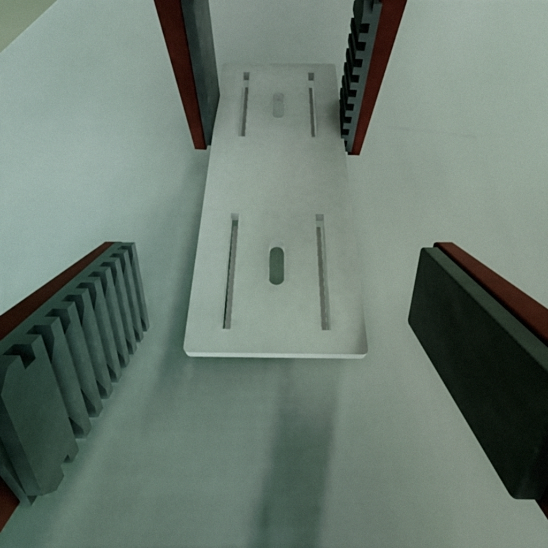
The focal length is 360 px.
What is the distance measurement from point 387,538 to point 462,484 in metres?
0.025

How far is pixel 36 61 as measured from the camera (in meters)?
0.194

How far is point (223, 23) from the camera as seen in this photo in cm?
21.3

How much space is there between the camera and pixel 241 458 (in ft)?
0.329

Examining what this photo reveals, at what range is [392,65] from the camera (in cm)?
19.3

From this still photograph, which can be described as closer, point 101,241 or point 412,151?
point 101,241

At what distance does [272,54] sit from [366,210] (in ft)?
0.376

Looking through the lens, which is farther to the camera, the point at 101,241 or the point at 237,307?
the point at 101,241

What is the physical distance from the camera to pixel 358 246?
13.5 cm

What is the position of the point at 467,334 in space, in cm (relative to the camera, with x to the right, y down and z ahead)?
(2.9, 0.9, 5.5)

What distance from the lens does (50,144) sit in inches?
6.39

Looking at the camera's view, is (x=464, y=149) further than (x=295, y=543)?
Yes

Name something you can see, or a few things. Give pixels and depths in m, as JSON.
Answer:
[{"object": "white slotted plate", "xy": [271, 176], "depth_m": 0.105}]

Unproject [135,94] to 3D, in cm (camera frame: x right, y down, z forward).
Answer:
(-6.9, -8.8, 18.0)

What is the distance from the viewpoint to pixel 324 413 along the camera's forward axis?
0.106 m

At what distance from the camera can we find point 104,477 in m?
0.098

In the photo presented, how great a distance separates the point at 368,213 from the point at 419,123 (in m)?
0.062

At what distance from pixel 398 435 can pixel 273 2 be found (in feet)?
0.815
